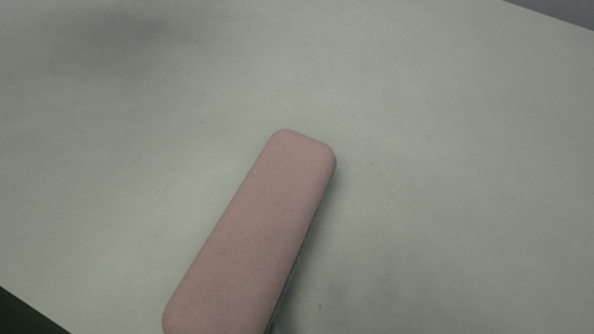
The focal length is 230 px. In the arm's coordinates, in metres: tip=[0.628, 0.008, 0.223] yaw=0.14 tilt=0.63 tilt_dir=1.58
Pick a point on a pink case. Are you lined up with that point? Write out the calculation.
Pink case: at (290, 196)
Where the gripper would land if lowered vertically: (322, 293)
Error right in the picture ≈ -0.030 m
Error up in the picture ≈ 0.072 m
Picture right, in the arm's axes = (cos(yaw), sin(yaw)) = (cos(0.14), sin(0.14)) = (0.990, 0.140)
Picture up, in the arm's axes = (-sin(yaw), cos(yaw)) = (-0.140, 0.990)
Move = error right * picture right + error up * picture up = -0.030 * (0.990, 0.140) + 0.072 * (-0.140, 0.990) = (-0.040, 0.067) m
Goal = tip + move = (0.628, 0.008) + (-0.040, 0.067) = (0.588, 0.075) m
Length of the move = sqrt((-0.040)^2 + 0.067^2) = 0.078 m
Lined up (within 0.02 m)? 0.078 >= 0.02, so no
